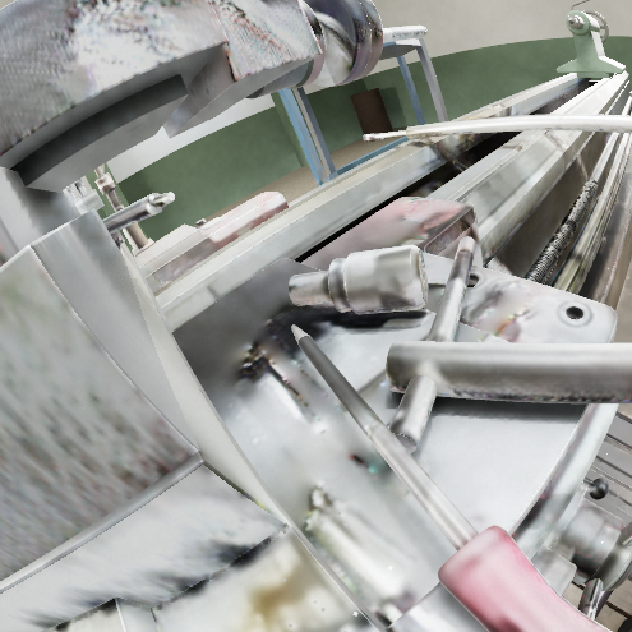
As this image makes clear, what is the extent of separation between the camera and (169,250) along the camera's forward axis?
0.43 meters

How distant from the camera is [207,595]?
0.07 m

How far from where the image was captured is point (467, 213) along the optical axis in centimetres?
23.9

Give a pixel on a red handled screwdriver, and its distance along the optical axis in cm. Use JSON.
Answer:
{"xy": [501, 577], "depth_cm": 4.3}

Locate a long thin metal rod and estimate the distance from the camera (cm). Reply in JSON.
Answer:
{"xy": [484, 125], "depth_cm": 45.1}

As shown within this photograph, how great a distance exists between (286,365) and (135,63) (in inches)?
5.30

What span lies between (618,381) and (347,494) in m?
0.09

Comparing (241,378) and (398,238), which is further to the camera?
(398,238)

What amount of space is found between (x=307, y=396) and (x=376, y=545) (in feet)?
0.22

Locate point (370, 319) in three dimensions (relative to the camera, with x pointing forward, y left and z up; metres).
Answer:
(0.160, -0.026, -0.002)

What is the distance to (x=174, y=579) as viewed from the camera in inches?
2.60

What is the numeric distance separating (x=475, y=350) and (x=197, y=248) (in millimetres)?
418

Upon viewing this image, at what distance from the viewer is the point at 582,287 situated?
0.73 m

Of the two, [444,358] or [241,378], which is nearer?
[444,358]

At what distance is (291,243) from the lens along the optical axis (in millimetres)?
463

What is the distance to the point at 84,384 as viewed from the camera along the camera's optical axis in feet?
0.15

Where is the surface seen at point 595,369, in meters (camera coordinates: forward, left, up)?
(0.074, -0.080, -0.016)

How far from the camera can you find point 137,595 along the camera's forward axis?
0.06 m

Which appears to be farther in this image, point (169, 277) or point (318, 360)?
point (169, 277)
